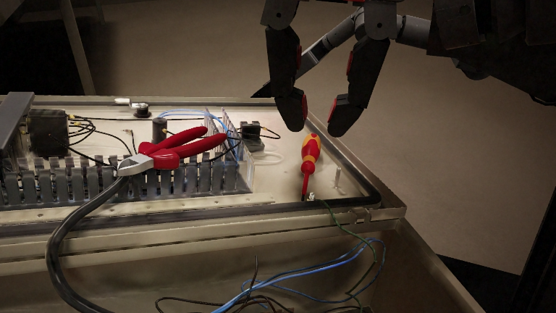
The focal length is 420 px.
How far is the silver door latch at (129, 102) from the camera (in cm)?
64.9
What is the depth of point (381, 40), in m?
0.506
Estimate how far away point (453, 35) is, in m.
0.278
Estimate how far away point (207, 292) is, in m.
0.496
